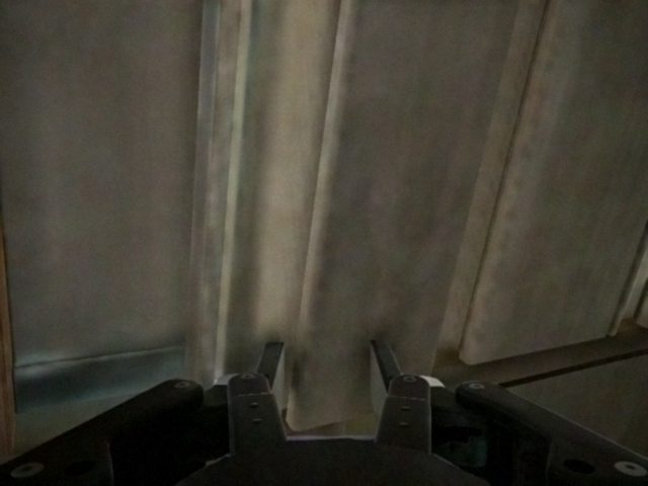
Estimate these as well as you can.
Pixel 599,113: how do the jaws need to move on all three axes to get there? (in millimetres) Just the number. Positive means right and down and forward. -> (127, -104, 53)
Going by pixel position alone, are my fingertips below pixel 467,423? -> no
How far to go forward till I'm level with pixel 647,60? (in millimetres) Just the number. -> 57
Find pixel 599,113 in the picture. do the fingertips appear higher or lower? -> lower
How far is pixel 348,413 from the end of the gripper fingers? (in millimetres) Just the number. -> 25
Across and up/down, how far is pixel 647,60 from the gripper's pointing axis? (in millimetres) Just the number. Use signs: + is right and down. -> (150, -129)
